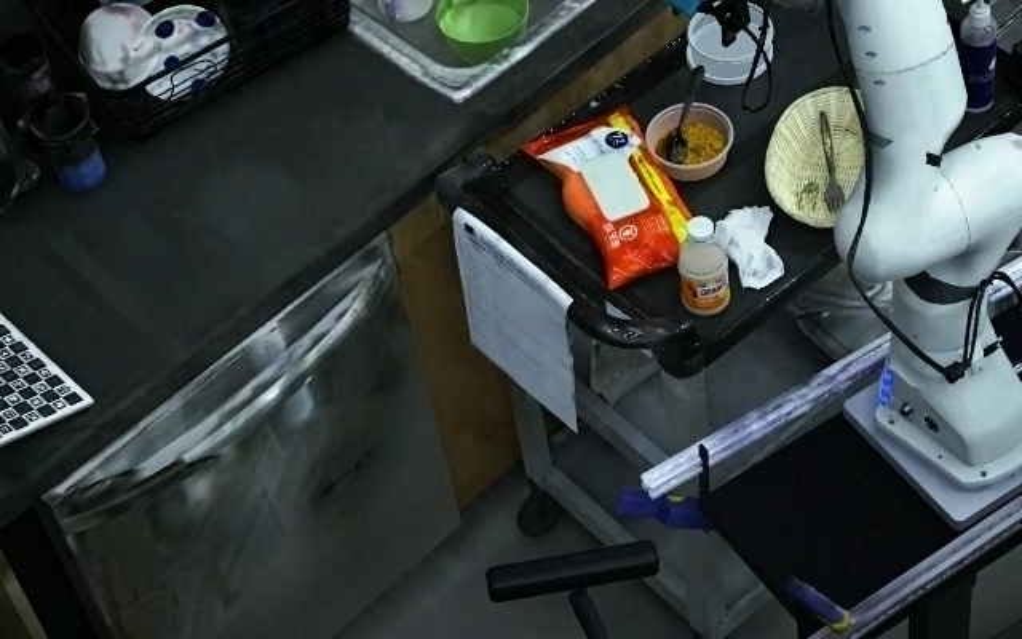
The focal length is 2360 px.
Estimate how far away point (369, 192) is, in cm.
316.9
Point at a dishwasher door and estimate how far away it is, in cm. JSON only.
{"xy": [246, 460], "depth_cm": 320.8}
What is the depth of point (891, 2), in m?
2.496
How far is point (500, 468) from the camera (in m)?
3.794
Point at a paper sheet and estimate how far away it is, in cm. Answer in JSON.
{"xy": [499, 299], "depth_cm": 306.9}
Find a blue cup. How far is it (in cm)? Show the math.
Position in the image: (58, 128)
Opposite edges: (61, 92), (61, 184)
Size in the image = 184 - 92 = 92 px
True size: about 13.0 cm
Depth = focal length * true size / size in the image = 2360 * 13.0 / 92 = 333.5 cm
